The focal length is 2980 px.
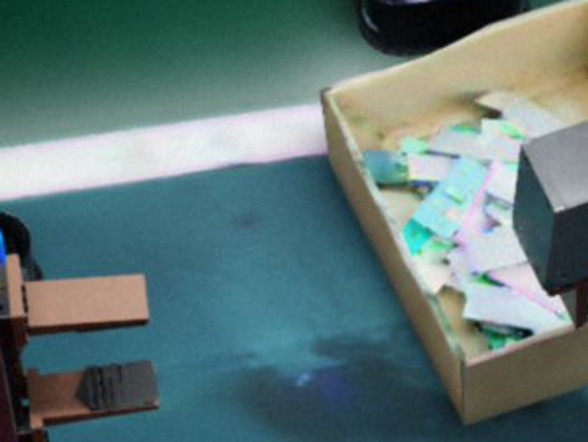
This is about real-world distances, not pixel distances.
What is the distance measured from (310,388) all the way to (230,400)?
48 millimetres

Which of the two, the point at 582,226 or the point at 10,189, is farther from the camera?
the point at 10,189

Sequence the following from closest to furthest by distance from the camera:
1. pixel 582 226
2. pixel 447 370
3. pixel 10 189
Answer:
1. pixel 582 226
2. pixel 447 370
3. pixel 10 189

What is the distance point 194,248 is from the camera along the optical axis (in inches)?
72.21

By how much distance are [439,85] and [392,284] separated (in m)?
0.13

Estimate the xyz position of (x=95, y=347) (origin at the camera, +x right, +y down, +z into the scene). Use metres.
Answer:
(-0.119, 0.076, 1.794)

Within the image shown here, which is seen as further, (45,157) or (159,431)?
(45,157)

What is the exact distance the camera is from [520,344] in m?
1.70

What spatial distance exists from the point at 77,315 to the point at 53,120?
0.44m

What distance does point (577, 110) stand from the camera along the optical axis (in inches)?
74.02

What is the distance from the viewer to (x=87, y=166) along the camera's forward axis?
1.87 metres

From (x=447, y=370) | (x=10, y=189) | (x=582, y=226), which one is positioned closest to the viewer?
(x=582, y=226)

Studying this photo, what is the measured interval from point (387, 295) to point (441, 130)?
120 millimetres

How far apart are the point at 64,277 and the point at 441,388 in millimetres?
242

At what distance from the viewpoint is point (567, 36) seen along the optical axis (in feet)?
6.07

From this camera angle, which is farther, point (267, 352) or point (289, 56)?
point (289, 56)

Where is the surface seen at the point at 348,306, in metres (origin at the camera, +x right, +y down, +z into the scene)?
(0.033, 0.052, 1.807)

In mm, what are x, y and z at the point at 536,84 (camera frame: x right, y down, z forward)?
(152, -86, 1878)

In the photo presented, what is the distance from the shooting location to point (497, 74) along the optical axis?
185.4 centimetres

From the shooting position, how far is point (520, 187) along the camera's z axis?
1.52 m

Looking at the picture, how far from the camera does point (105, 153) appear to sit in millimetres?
1874

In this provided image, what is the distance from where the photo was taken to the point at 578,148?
4.899 ft

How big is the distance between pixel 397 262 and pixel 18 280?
0.36 m
